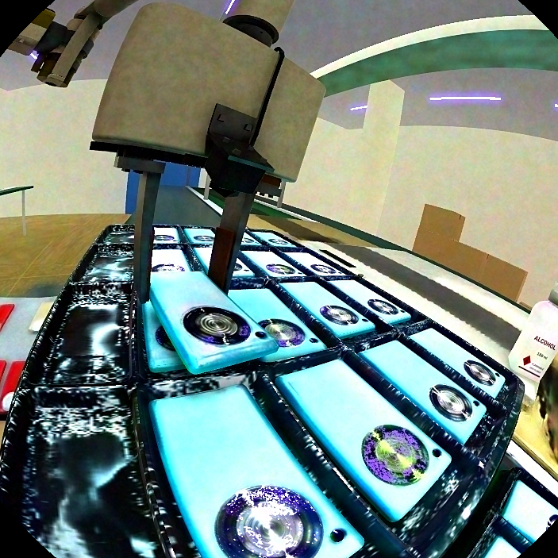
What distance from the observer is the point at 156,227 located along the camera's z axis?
427mm

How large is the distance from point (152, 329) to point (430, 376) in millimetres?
206

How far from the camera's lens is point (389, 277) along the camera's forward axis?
1.631 ft

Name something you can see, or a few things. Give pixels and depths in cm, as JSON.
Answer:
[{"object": "alcohol pump bottle", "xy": [536, 346], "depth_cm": 18.3}, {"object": "light cyan smartphone", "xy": [198, 340], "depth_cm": 11.8}]

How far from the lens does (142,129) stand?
95 millimetres

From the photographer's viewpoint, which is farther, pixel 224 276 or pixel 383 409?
pixel 224 276

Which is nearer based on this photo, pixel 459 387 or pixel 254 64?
pixel 254 64

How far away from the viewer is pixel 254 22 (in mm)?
102

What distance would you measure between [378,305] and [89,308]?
290 millimetres

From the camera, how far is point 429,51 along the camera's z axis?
8.56 inches

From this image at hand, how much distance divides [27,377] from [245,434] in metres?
0.12

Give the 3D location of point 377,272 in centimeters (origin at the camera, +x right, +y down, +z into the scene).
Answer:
(21.4, -1.4, 51.3)

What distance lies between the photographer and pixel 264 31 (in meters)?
0.10

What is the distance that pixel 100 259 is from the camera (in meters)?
0.26

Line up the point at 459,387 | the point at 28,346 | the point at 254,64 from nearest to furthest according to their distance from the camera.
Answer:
1. the point at 254,64
2. the point at 459,387
3. the point at 28,346

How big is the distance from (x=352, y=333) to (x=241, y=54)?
22.4 centimetres

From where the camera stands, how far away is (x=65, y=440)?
0.07m

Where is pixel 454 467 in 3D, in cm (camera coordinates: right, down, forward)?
(9.7, 10.5, 8.6)
